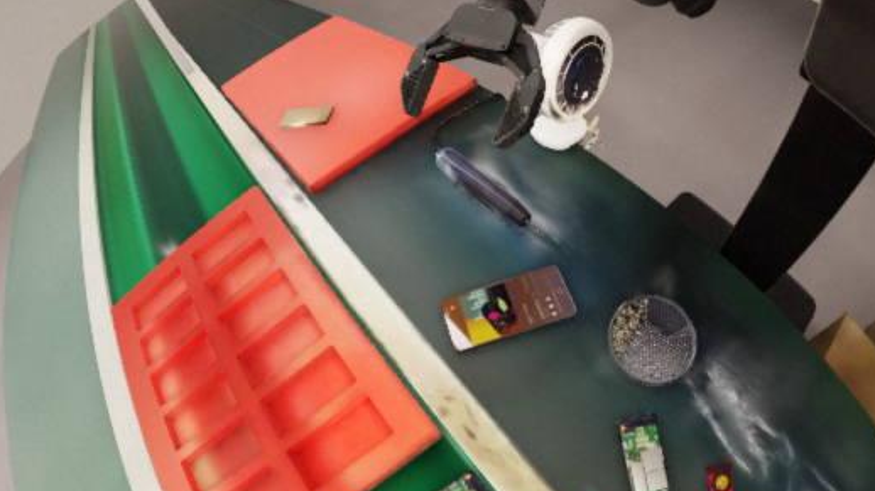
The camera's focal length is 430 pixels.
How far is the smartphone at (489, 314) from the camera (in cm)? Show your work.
True size ≈ 16.3 cm
Opposite edges: (447, 328), (567, 289)
Apparent size = √((567 − 447)² + (328 − 289)²) = 126 px
Distance from the camera = focal length × true size ÷ apparent size = 430 × 16.3 ÷ 126 = 55.6 cm
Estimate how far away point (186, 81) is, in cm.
115.4
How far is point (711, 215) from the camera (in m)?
1.020
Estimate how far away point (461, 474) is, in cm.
47.1
